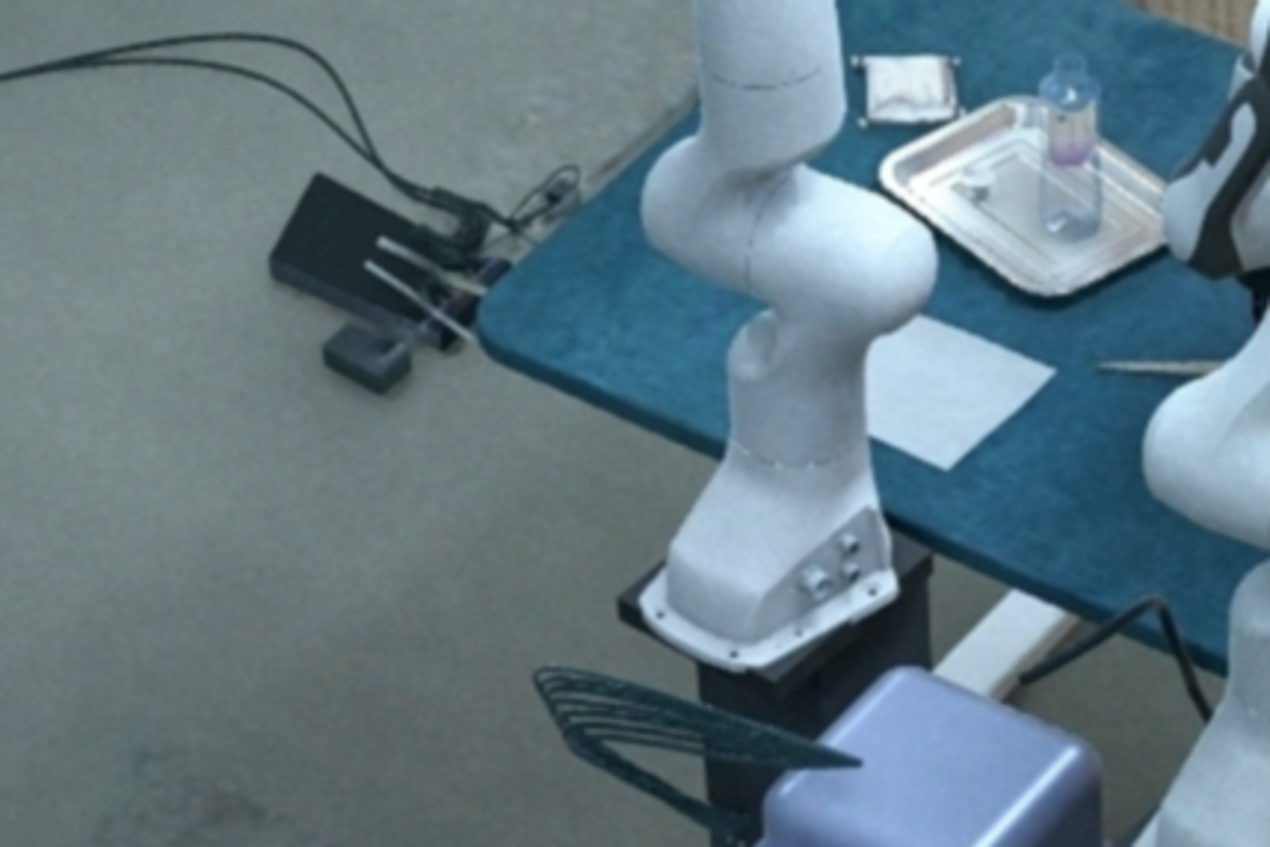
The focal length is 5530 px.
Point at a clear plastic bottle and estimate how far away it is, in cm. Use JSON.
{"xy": [1070, 108], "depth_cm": 478.9}
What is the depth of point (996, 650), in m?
5.537
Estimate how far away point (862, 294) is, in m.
4.281
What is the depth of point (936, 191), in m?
4.960
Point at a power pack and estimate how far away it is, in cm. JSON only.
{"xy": [374, 356], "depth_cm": 597.3}
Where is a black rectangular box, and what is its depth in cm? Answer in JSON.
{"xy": [333, 220], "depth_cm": 615.8}
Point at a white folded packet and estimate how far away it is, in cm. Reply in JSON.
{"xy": [925, 96], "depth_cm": 503.7}
